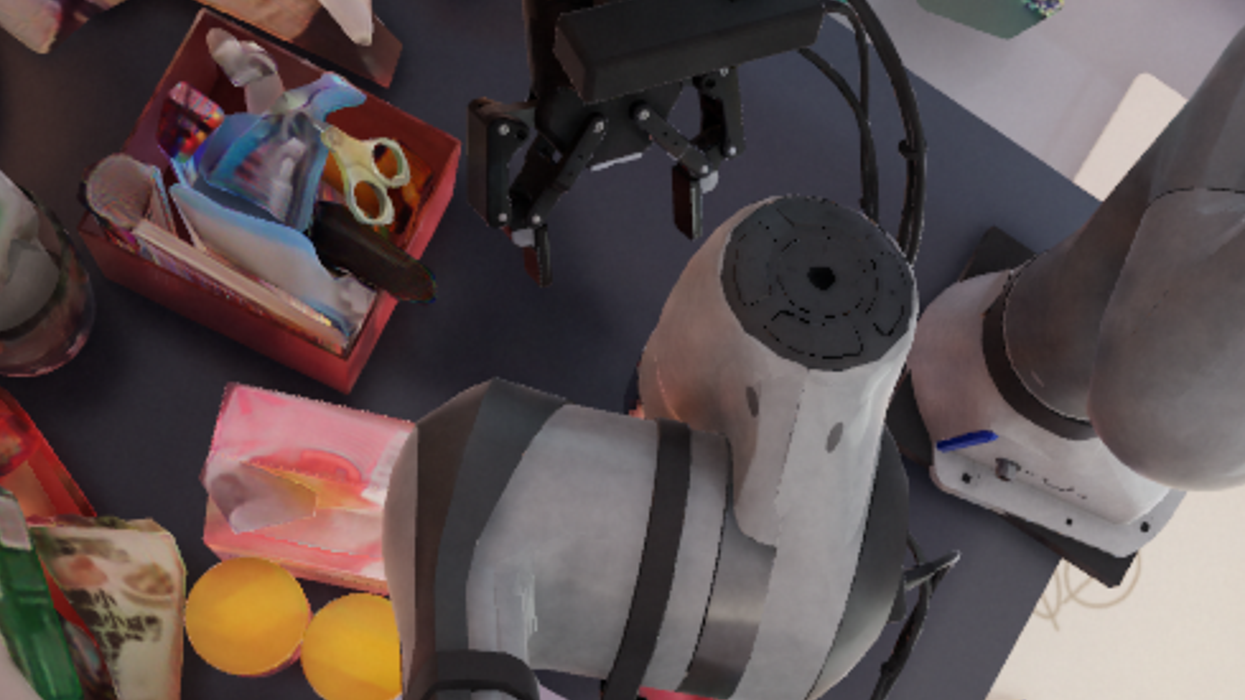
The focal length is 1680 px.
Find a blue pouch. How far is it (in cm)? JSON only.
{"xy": [288, 159], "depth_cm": 95.4}
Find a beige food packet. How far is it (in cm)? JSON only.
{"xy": [136, 568], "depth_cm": 94.7}
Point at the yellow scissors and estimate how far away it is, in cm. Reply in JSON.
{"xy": [357, 169], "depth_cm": 96.0}
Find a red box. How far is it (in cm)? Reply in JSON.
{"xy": [182, 288], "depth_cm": 96.9}
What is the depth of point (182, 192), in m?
0.906
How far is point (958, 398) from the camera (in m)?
1.086
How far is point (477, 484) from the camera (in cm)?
55.4
